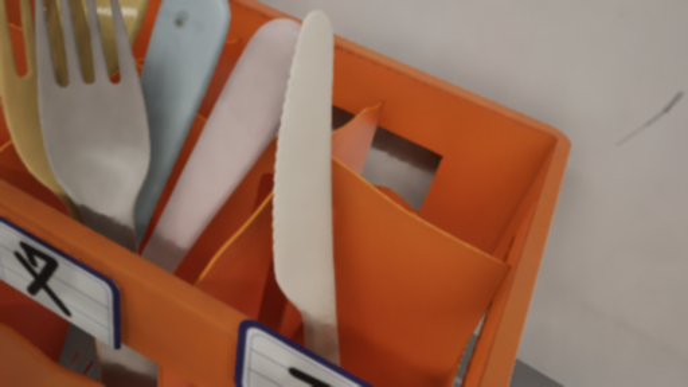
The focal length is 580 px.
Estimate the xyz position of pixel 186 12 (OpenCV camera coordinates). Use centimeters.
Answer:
(-4.4, -5.0, 16.0)

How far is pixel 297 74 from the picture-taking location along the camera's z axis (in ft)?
0.475

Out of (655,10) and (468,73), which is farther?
(468,73)

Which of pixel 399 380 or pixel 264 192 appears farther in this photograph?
pixel 264 192

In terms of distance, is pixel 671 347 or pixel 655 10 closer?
pixel 655 10

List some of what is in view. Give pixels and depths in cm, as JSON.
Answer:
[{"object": "grey fork", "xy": [81, 157], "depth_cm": 15.2}, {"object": "pink utensil", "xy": [178, 227], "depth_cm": 17.5}, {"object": "white knife", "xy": [307, 118], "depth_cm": 14.9}]

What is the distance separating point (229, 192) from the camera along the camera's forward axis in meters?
0.168

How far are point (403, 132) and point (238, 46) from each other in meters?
0.074

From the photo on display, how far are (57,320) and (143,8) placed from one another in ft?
0.358

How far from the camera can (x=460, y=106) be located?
0.206 metres

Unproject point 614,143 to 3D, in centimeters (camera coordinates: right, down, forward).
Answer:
(10.0, -1.9, 21.5)

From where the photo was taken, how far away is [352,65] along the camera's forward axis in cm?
21.6

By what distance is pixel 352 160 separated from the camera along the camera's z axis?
21.3cm

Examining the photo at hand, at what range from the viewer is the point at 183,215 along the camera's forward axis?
0.568ft

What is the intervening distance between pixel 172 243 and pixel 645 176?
17.0 centimetres

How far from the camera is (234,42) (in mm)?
225

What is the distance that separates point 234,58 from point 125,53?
0.297 ft

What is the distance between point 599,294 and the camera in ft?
0.810
